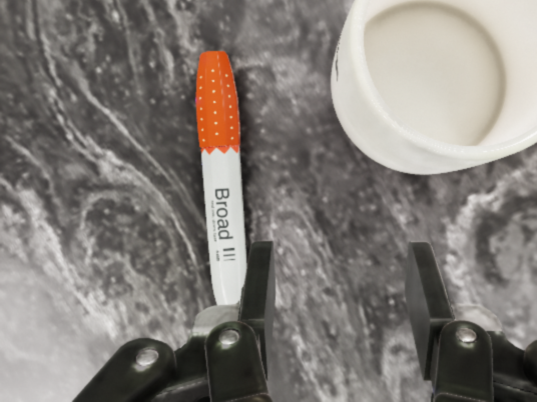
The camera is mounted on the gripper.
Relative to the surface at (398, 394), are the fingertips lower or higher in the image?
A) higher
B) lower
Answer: A)
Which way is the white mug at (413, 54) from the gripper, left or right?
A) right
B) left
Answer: A)
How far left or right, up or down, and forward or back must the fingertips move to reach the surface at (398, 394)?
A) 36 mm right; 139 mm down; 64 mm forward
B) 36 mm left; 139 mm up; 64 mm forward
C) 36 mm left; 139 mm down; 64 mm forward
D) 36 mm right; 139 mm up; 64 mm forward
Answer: A)
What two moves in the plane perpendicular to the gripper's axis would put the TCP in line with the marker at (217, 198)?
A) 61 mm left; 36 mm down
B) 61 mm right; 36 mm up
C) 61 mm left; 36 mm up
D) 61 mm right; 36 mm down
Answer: A)
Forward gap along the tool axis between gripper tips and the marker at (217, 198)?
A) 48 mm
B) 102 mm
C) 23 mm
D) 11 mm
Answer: B)
